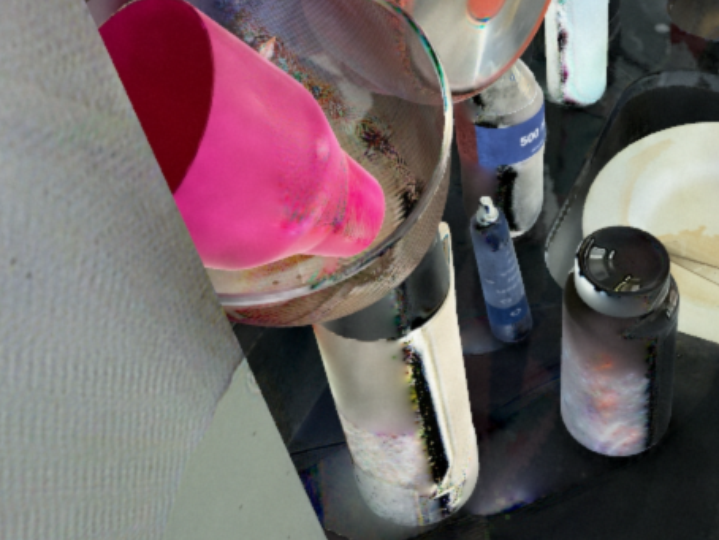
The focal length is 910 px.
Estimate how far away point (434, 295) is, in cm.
47.3
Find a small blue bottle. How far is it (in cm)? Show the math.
Pixel: (486, 243)
Opposite edges: (481, 280), (519, 271)
Span in the image = √((519 − 481)² + (280 − 271)²) = 39 px
Physical span ≈ 2.9 cm
Depth = focal length × physical span ÷ span in the image = 910 × 2.9 ÷ 39 = 67.7 cm
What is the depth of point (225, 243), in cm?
33.3
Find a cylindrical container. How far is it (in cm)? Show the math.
Pixel: (607, 409)
Opposite edges: (562, 359), (674, 366)
Span in the image = √((674 − 562)² + (366 − 359)²) = 112 px
Physical span ≈ 7.3 cm
Depth = focal length × physical span ÷ span in the image = 910 × 7.3 ÷ 112 = 59.3 cm
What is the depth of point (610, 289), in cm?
53.7
